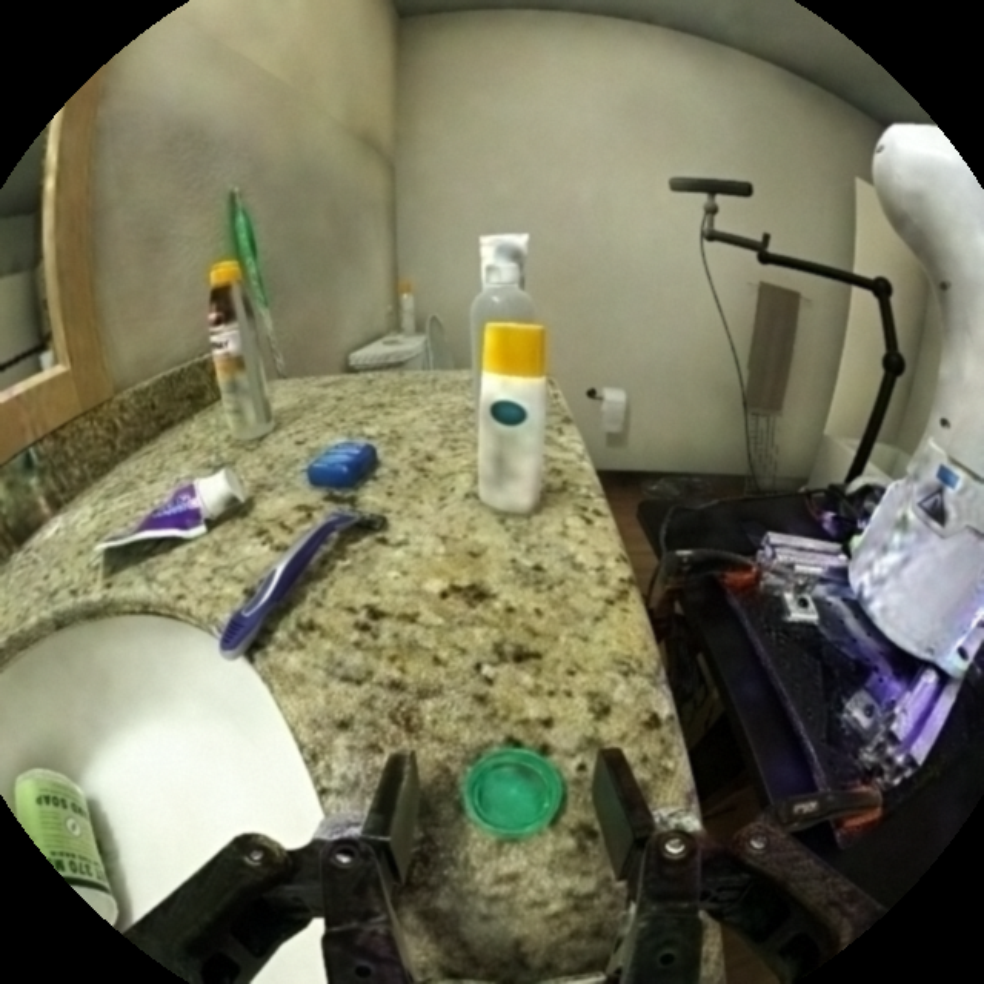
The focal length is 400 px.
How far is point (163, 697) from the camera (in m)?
0.204
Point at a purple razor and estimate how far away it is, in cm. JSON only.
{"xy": [245, 632], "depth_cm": 14.8}
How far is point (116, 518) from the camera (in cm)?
24.0
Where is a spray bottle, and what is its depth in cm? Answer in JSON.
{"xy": [243, 415], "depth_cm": 36.0}
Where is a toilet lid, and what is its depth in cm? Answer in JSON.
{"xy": [440, 345], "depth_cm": 125.1}
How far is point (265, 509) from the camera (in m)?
0.257
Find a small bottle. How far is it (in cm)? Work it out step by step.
Location: (503, 488)
Endpoints: (478, 442), (544, 444)
Size in pixels = sqrt((544 - 478)^2 + (444 - 442)^2) = 66 px
Real size ≈ 4.1 cm
Depth = focal length * real size / size in pixels = 400 * 4.1 / 66 = 24.8 cm
